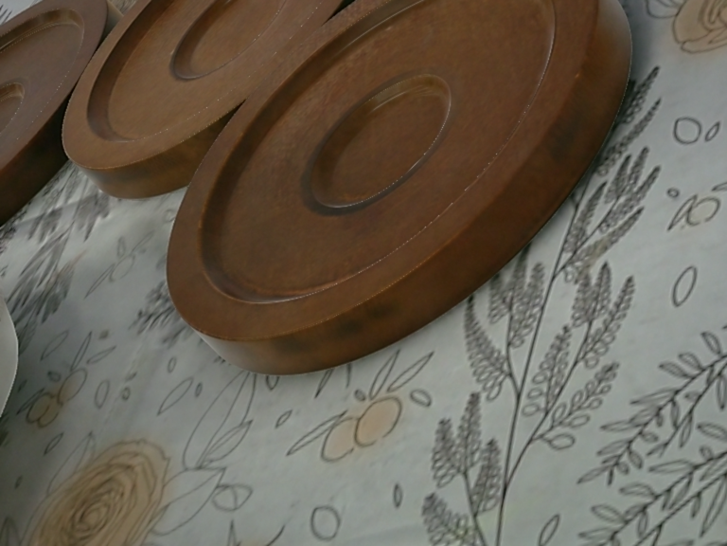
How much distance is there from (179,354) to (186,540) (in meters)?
0.06

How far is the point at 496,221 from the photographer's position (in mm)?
312

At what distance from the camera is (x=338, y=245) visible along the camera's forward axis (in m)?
0.34

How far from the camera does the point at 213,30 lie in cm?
46.7

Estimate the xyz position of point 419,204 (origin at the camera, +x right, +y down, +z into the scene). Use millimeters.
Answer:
(11, -13, 332)

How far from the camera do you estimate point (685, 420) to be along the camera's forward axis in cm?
26.1

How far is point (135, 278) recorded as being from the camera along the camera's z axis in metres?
0.41

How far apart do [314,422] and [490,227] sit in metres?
0.05

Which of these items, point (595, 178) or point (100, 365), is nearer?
point (595, 178)

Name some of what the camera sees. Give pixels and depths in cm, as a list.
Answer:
- brown coaster (360, 168): 36.3 cm

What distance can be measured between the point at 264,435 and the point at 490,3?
10.5cm

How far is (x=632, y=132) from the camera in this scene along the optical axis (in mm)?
320

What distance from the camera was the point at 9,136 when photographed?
0.50 m

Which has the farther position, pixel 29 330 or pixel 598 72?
pixel 29 330

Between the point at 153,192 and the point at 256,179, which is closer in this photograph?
the point at 256,179

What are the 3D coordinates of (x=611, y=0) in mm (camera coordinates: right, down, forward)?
(48, -53, 341)

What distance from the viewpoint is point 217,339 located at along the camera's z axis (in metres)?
0.34

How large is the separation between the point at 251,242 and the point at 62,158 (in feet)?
0.45
